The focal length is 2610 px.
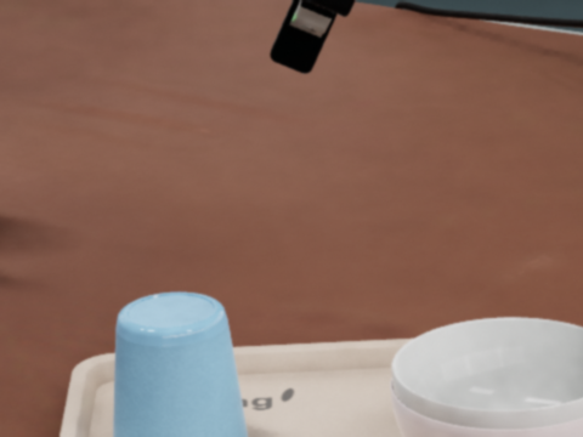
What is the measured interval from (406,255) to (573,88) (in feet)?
1.19

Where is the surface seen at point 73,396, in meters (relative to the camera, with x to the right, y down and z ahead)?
(-0.121, 0.099, 1.451)

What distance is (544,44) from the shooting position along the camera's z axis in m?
2.10

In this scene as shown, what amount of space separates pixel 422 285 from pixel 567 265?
0.10 m

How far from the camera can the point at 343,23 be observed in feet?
7.14

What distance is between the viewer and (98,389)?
1489 mm

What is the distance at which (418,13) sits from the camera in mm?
2182

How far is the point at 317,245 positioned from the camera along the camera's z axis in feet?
5.58

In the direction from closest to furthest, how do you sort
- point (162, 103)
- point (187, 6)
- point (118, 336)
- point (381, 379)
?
point (118, 336), point (381, 379), point (162, 103), point (187, 6)

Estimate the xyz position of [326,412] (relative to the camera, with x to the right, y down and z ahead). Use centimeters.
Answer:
(1.9, 10.7, 144.6)

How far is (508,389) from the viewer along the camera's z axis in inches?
55.25

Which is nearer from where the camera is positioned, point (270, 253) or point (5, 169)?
point (270, 253)

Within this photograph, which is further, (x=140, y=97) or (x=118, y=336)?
(x=140, y=97)

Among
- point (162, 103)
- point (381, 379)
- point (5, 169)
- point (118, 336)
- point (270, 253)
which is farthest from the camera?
point (162, 103)

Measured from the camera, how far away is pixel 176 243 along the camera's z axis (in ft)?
5.64

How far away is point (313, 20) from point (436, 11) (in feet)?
3.05

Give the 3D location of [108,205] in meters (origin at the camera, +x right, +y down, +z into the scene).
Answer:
(-0.126, -0.009, 1.793)

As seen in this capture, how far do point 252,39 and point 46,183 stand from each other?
364 mm

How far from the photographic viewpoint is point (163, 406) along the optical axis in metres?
1.37

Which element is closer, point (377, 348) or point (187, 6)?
point (377, 348)

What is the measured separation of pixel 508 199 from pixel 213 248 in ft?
0.68

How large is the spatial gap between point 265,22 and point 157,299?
0.83 m

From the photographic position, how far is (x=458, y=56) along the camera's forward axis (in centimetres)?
207.9
